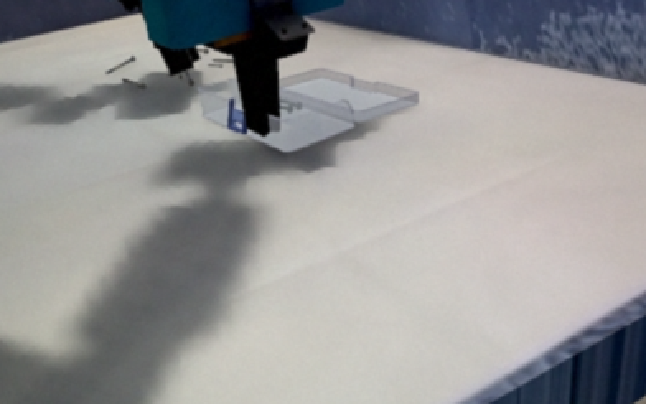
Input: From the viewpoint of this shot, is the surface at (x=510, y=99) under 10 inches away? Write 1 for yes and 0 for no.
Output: 0
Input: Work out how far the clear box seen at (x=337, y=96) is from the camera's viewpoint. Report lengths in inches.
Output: 23.2 inches
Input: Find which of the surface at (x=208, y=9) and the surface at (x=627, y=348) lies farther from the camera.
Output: the surface at (x=208, y=9)
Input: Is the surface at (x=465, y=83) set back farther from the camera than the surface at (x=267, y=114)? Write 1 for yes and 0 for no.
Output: 1
